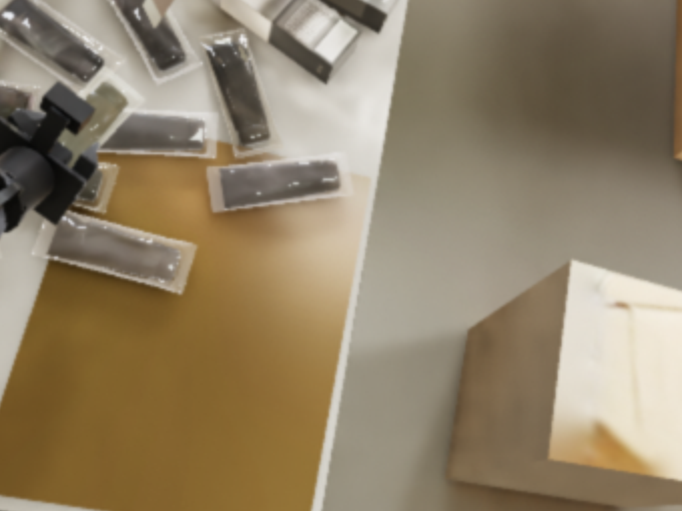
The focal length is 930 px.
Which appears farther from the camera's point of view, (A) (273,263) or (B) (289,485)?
(A) (273,263)

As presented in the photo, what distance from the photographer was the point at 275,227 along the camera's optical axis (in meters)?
1.077

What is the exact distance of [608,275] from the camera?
1.375 metres

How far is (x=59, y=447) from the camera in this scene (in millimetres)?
972

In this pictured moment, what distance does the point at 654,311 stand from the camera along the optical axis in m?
1.372

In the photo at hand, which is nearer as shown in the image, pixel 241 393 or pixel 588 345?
pixel 241 393

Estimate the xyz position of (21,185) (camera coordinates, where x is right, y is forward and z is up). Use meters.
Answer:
(-0.289, 0.840, 0.064)

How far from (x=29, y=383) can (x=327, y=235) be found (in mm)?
363

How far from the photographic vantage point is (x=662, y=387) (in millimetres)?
1341

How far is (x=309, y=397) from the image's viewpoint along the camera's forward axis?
1.030 m

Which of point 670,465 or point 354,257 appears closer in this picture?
point 354,257

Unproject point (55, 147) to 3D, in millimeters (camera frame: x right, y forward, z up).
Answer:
(-280, 909, 106)

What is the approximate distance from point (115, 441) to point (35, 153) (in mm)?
312

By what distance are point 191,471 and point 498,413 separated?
0.695 metres

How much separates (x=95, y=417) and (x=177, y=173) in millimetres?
288

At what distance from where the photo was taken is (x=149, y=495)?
97.4cm

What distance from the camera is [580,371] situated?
4.349 feet
